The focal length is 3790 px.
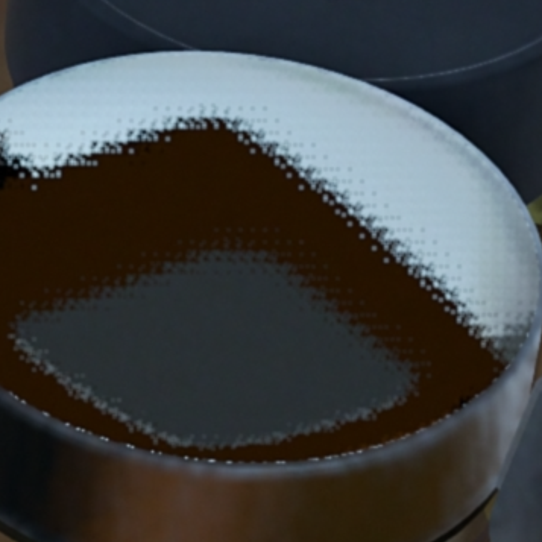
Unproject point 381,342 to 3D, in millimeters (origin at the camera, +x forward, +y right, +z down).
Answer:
(457, 13, 9)

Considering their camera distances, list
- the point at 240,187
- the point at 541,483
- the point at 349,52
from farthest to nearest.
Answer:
1. the point at 349,52
2. the point at 240,187
3. the point at 541,483

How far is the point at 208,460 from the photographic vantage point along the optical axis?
0.44 meters

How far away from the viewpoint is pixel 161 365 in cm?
45.0

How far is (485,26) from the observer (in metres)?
0.52

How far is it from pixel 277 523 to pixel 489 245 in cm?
5.1

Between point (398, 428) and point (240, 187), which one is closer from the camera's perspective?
point (398, 428)

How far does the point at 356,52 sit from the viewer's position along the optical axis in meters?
0.52

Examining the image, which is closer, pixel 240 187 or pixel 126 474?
pixel 126 474

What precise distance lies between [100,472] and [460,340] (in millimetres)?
48

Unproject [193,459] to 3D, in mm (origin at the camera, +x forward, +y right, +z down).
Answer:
(439, -9, 22)

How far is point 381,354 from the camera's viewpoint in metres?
0.46

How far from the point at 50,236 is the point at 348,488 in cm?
5.2

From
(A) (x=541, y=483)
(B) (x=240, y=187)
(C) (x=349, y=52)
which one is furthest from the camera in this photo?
(C) (x=349, y=52)

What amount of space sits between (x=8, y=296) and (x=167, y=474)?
33 mm

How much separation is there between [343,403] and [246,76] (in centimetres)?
6.3

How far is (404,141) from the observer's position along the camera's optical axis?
1.599ft

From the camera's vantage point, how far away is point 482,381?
0.45 metres

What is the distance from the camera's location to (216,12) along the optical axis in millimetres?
521

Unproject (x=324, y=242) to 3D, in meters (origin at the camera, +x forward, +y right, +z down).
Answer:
(0.470, 0.007, -0.004)

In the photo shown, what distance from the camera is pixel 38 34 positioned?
0.53m

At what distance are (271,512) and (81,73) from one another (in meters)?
0.08

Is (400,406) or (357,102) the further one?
(357,102)
